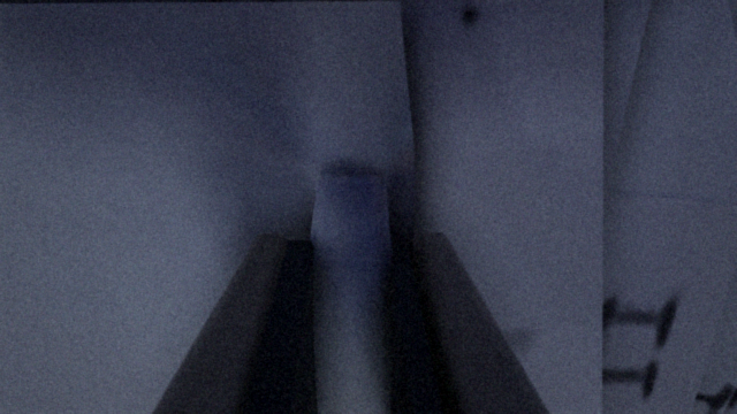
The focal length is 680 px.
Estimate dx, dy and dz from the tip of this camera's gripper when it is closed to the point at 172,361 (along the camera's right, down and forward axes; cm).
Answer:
(-2.4, 0.7, 1.1)

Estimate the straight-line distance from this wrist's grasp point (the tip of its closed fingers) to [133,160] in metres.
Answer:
0.033

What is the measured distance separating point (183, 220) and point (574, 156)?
0.053 metres

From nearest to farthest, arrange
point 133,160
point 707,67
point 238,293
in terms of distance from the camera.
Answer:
point 238,293
point 133,160
point 707,67

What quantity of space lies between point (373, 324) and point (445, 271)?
1.0 centimetres

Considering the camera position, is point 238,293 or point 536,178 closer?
point 238,293

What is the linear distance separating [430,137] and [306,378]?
42 millimetres

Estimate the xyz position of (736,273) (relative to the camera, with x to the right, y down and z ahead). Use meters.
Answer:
(0.067, 0.012, 0.125)

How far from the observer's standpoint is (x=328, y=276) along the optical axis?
2.81 inches

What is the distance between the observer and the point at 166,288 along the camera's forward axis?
0.288ft

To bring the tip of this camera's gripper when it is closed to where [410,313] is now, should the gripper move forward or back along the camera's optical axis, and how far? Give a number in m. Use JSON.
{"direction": "back", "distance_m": 0.020}

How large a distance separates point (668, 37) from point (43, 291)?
4.00 inches

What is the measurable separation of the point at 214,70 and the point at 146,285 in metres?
0.029

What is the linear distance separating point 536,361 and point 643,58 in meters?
0.053

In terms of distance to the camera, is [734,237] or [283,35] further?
[734,237]

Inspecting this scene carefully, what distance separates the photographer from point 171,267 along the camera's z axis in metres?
0.087

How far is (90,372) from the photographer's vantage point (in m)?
0.092

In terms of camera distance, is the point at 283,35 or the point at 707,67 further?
the point at 707,67

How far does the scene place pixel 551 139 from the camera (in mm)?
93

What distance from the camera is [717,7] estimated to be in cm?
11.0

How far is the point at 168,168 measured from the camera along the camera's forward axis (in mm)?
83

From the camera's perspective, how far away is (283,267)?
2.70 inches

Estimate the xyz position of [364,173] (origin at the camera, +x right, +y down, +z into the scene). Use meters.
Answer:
(0.000, -0.004, 0.078)

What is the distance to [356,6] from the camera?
0.256 feet

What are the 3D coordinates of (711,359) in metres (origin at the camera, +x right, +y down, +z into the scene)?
(0.065, 0.029, 0.130)

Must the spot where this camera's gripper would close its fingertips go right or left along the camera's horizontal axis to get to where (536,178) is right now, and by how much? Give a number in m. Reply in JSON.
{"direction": "right", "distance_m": 0.025}

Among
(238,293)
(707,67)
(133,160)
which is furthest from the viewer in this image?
(707,67)
